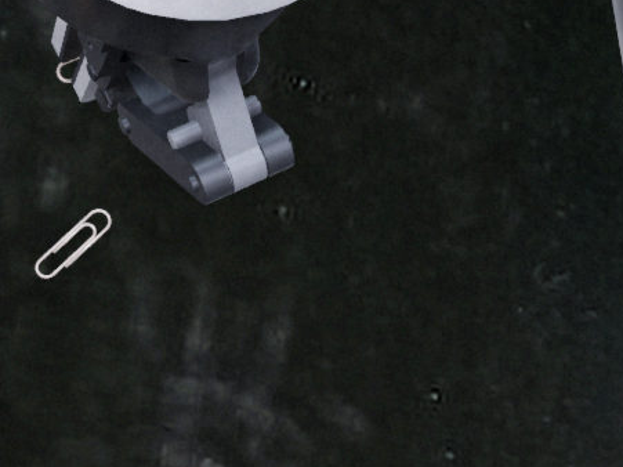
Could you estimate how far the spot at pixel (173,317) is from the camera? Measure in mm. Roughly 575 mm from the viewpoint.
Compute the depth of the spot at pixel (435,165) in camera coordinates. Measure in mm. Somewhere near 601 mm.
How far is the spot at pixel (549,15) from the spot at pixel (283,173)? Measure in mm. Close to 108 mm.
